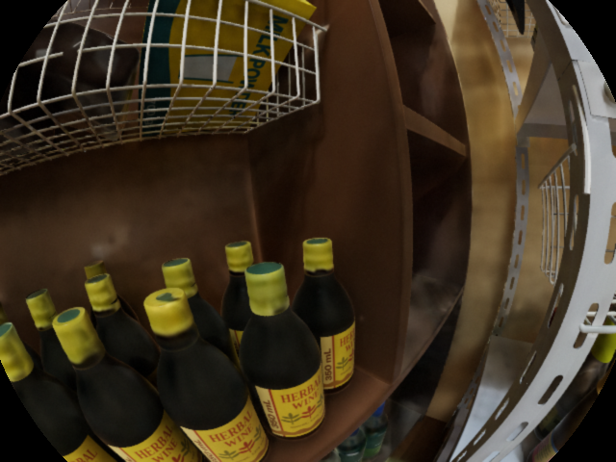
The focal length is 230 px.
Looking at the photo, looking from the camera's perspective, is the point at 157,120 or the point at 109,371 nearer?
the point at 109,371

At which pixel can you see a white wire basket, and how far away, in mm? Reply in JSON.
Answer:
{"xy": [293, 15], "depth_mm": 150}

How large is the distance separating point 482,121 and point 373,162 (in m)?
0.379

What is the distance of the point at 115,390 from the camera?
0.256ft

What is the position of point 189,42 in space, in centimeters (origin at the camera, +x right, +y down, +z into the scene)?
(-10.8, -17.1, 14.0)

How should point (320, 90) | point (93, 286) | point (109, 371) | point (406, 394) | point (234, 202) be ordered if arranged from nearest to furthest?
point (109, 371), point (93, 286), point (320, 90), point (234, 202), point (406, 394)

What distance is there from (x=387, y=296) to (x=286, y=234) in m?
0.158

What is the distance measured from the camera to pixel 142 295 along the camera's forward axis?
254mm

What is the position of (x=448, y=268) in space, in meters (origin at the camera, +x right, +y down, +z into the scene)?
(0.315, 0.083, 0.448)

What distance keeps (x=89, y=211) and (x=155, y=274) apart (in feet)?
0.419

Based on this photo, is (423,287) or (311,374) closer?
(311,374)

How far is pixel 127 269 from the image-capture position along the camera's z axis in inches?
9.40

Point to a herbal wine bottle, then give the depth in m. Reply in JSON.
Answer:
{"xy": [290, 373], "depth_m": 0.137}

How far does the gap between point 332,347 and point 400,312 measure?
2.84 inches

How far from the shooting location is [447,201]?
42.6cm

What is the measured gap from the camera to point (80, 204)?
0.187 m

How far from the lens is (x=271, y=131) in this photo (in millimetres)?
286

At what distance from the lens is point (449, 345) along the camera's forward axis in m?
0.456

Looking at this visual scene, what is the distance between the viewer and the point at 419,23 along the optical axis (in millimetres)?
323
